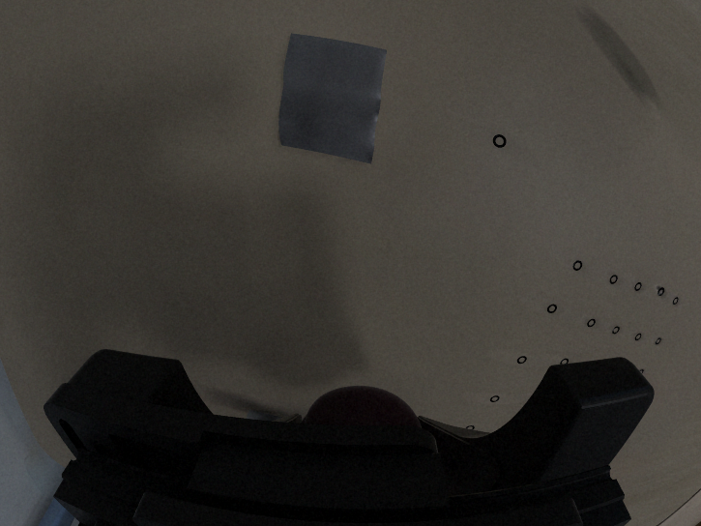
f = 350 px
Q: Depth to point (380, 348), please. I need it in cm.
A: 18.6
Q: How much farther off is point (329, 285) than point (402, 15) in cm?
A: 5.1
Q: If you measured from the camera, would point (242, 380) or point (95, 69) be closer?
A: point (95, 69)
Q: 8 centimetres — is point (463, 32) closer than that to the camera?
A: No.
